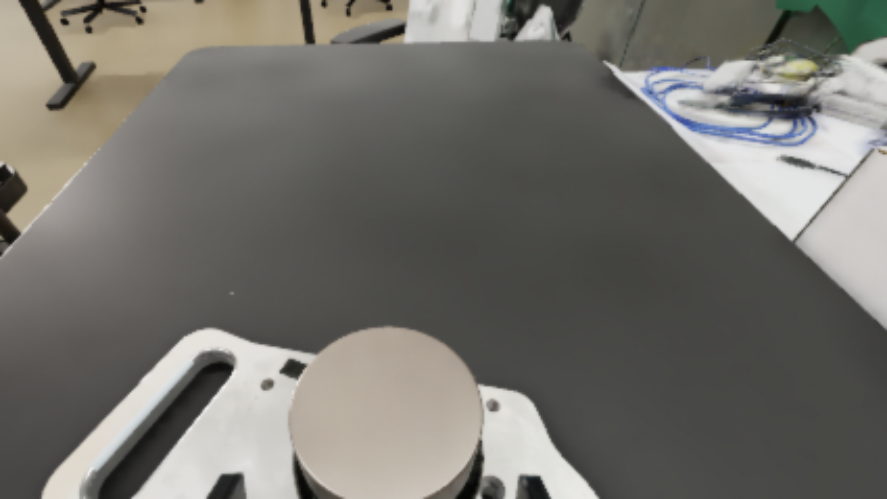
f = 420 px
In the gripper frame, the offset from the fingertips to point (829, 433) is 26.3 cm to the right, 4.6 cm down and 9.7 cm forward.
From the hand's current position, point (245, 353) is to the left.
